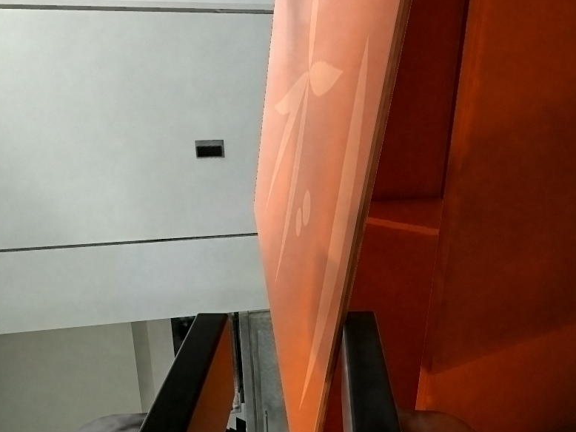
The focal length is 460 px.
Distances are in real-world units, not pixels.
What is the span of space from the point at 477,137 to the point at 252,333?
6.294 ft

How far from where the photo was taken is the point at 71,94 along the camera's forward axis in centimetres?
165.4

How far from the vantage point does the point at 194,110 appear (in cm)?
170.8

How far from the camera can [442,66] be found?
0.278 meters

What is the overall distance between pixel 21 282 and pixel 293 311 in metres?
1.882

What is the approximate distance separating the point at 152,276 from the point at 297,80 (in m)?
1.732

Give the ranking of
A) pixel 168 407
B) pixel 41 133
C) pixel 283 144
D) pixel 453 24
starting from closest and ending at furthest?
pixel 168 407, pixel 283 144, pixel 453 24, pixel 41 133

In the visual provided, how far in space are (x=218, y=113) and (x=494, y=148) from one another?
170.1cm

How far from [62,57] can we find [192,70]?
0.421m

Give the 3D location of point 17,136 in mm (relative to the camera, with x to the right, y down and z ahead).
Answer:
(-919, -269, 1658)

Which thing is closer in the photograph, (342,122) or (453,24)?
(342,122)

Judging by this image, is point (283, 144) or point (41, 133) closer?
point (283, 144)

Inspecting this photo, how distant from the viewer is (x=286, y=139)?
181 millimetres

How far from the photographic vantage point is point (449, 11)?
0.267 metres

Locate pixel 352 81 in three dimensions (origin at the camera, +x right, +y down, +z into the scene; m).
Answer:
(0.013, -0.028, 0.095)

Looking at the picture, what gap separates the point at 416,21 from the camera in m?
0.267

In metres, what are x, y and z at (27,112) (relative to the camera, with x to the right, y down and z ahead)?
(-0.878, -0.348, 1.649)

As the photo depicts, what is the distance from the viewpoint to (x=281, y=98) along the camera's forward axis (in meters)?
0.203

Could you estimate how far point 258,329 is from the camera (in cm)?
192.1

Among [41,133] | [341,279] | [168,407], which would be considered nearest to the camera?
[168,407]

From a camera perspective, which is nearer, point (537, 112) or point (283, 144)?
point (537, 112)

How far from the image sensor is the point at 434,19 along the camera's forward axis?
268mm

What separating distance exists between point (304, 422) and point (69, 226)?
5.891 ft
